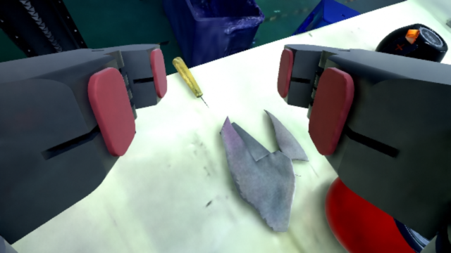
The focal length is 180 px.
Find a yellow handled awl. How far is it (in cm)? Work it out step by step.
Pixel: (198, 93)
Opposite edges: (175, 58), (206, 105)
Span in the image = √((206 - 175)² + (105 - 58)²) = 56 px
Real span ≈ 9.7 cm
Depth = focal length · real span / span in the image = 180 · 9.7 / 56 = 31.2 cm
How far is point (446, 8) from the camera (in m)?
0.84
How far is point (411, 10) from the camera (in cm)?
72.1
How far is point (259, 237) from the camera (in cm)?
24.1
